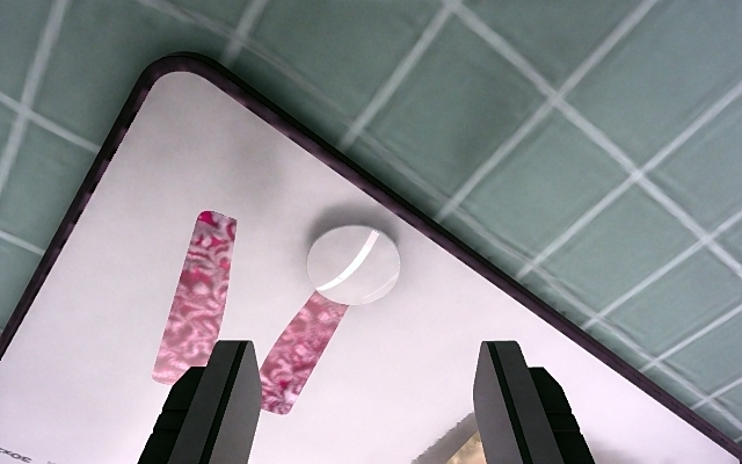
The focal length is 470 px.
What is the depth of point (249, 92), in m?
0.124
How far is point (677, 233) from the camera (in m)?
0.156
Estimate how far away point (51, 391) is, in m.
0.188
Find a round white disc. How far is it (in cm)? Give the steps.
Pixel: (346, 259)
Edges: (305, 263), (400, 263)
Span in pixels = 400 − 305 = 95 px
True span ≈ 2.9 cm
Distance = focal length × true span ÷ span in pixels = 470 × 2.9 ÷ 95 = 14.3 cm
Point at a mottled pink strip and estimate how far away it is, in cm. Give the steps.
Pixel: (215, 245)
Edges: (175, 293), (224, 308)
Span in pixels = √((224 − 175)² + (308 − 293)²) = 51 px
True span ≈ 1.7 cm
Distance = focal length × true span ÷ span in pixels = 470 × 1.7 ÷ 51 = 15.7 cm
